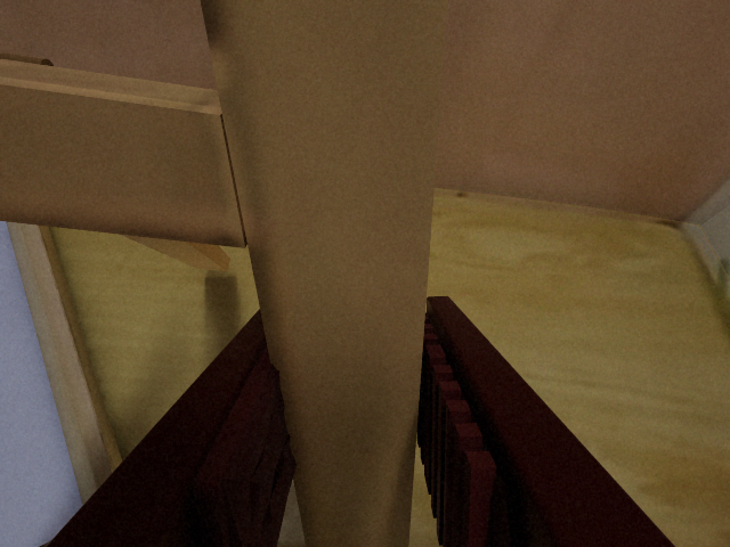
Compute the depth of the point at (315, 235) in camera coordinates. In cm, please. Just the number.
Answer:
4.2
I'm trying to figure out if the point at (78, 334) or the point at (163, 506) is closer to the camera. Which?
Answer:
point at (163, 506)
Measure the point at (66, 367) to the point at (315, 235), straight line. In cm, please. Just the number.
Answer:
23.2
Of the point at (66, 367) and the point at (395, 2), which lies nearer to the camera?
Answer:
point at (395, 2)
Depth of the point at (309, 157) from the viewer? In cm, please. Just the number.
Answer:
3.8
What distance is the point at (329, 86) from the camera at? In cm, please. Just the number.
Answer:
3.5
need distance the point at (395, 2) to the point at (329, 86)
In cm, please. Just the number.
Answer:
0.8
